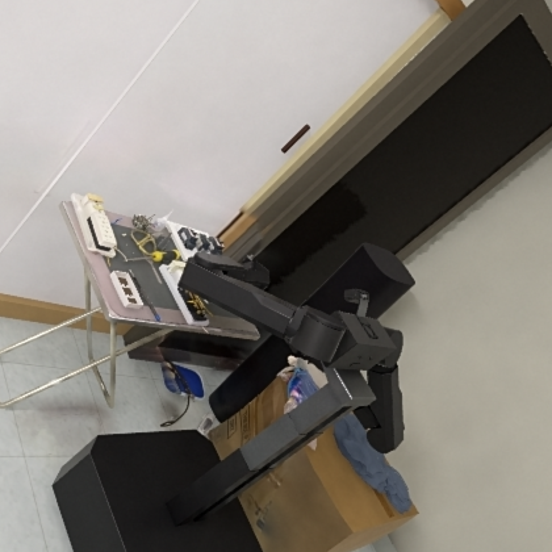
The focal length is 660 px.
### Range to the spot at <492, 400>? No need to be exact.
3.2 m

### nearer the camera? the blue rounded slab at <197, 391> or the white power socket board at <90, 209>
The white power socket board

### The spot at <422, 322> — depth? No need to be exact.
3.4 m

